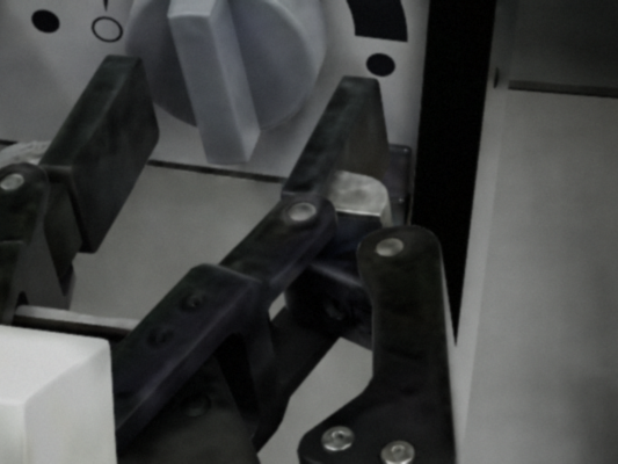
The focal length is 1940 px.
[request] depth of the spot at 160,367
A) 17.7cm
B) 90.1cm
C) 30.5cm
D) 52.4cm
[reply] C) 30.5cm
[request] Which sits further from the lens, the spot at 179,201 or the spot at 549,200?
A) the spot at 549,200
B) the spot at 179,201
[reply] A) the spot at 549,200
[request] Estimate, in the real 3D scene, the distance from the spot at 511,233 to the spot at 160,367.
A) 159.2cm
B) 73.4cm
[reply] B) 73.4cm
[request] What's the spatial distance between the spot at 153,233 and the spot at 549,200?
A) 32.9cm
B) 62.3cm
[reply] B) 62.3cm
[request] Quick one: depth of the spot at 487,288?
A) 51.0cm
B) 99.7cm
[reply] B) 99.7cm
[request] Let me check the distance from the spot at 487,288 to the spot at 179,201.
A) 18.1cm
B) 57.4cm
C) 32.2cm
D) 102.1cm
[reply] B) 57.4cm
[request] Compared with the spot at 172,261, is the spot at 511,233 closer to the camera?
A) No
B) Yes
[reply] A) No
